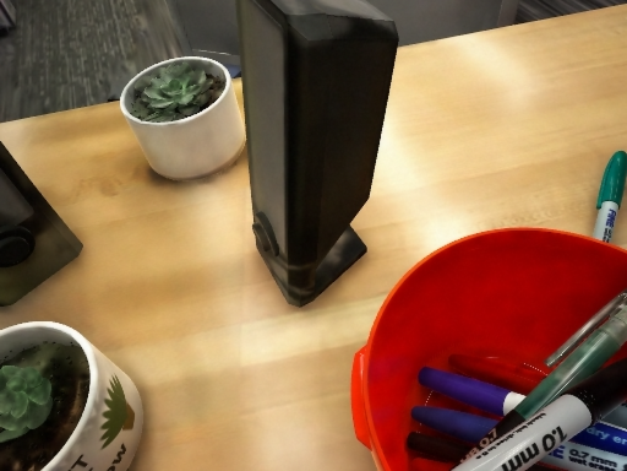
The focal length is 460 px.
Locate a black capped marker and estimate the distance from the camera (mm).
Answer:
[565, 411], 157 mm

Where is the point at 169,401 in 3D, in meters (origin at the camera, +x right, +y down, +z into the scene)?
(-0.078, 0.090, 0.251)

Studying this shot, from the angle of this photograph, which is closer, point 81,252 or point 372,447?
point 372,447

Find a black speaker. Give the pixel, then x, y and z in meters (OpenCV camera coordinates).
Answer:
(294, 160), at (-0.008, -0.032, 0.193)

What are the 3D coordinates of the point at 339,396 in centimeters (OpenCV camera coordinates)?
(1.4, 8.5, 24.3)

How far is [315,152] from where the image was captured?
0.624ft

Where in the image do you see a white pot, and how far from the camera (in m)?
(158, 112), 0.317 m

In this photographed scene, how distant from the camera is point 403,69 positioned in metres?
0.415

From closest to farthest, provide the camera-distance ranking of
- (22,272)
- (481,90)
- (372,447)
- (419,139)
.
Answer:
1. (372,447)
2. (22,272)
3. (419,139)
4. (481,90)

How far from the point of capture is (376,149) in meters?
0.229

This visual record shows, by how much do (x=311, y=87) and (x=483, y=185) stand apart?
197mm

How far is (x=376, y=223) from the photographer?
0.311 metres

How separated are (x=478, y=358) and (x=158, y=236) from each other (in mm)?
221

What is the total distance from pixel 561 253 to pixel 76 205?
1.067ft

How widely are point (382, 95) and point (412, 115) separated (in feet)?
0.596

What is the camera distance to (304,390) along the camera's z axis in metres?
0.247

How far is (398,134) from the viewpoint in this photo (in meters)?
0.363

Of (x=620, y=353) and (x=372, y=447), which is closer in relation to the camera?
(x=372, y=447)

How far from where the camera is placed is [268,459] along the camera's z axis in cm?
22.8

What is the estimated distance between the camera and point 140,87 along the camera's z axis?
1.119ft
